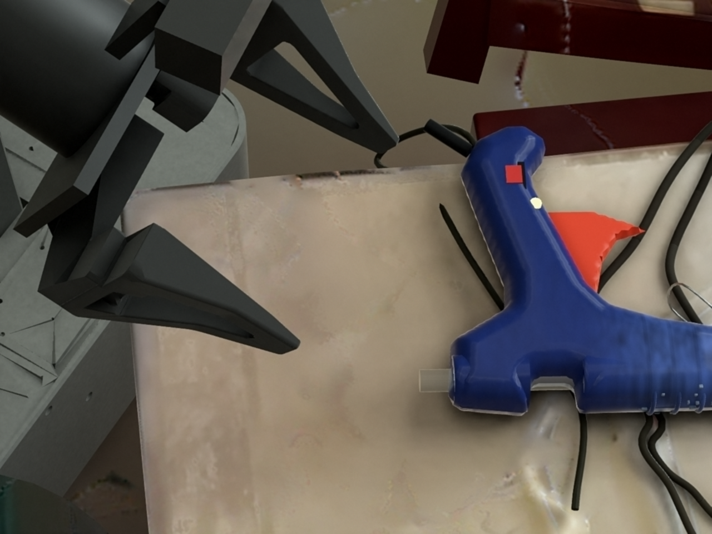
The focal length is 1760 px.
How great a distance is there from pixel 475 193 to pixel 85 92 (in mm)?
348

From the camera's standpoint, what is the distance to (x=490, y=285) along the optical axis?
0.895 meters

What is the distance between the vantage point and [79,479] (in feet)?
5.509

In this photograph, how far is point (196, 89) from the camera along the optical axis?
23.33 inches

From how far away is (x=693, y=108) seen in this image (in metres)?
1.268

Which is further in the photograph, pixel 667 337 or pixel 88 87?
pixel 667 337

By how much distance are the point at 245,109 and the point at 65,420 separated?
48.6cm

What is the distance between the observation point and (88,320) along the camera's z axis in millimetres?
1480

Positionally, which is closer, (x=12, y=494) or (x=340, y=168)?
(x=12, y=494)

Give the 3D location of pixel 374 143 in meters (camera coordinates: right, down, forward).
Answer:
(0.007, -0.047, 0.664)

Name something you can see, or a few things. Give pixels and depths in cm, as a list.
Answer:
- blue hot glue gun [599, 364]: 84.6 cm
- black power cord [654, 464]: 85.4 cm

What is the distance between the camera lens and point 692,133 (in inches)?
49.56

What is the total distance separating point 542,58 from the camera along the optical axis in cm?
190.8

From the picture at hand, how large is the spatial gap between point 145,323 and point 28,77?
0.099 metres

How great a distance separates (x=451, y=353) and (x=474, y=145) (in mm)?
119

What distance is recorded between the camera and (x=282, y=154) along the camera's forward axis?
184.5 cm

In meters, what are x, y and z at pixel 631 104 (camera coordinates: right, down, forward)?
(0.198, -0.117, 1.268)

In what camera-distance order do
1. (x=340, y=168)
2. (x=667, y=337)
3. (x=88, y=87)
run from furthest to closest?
(x=340, y=168)
(x=667, y=337)
(x=88, y=87)
